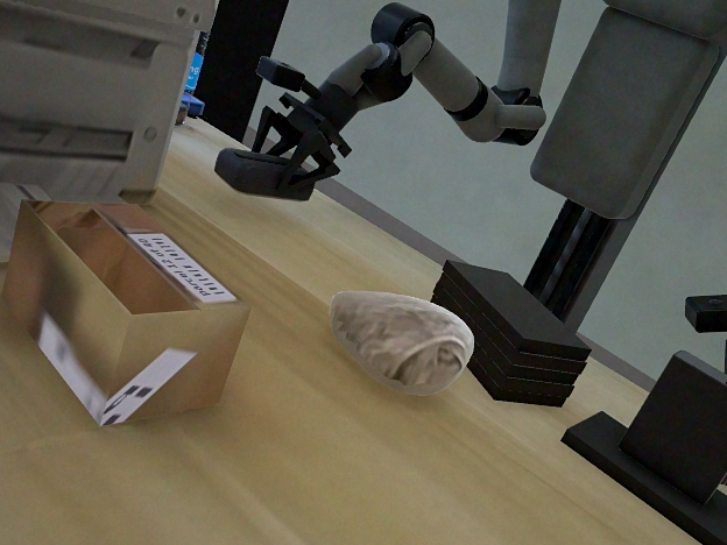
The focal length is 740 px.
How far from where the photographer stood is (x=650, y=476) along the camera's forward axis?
64.5 centimetres

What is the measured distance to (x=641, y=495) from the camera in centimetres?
62.8

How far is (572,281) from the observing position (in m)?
1.269

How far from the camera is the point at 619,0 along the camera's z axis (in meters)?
1.062

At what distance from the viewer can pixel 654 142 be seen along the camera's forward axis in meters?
1.071

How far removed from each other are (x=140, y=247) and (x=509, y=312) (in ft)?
1.212

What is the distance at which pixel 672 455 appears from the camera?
0.639 meters

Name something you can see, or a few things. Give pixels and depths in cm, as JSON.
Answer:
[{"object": "dark grey power bank", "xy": [680, 430], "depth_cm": 63.4}, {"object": "small open cardboard box", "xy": [64, 271], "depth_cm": 48.8}, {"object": "flat black slab", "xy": [724, 515], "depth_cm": 63.0}, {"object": "larger black case", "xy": [245, 163], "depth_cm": 87.2}]

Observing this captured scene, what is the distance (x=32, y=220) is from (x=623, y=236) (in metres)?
1.041

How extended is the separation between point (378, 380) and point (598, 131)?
0.657 meters

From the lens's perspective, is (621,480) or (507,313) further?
(507,313)

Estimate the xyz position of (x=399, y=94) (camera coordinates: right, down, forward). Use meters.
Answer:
(0.044, -0.219, 0.913)

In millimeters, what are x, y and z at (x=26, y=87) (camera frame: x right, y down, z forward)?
(-294, -161, 650)

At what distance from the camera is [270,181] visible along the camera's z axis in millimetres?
890

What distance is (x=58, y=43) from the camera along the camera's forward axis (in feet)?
2.143

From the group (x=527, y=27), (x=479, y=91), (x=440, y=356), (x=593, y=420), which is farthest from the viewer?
(x=527, y=27)

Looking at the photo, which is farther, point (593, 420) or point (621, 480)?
point (593, 420)

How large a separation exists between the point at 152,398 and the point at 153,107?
0.387 meters
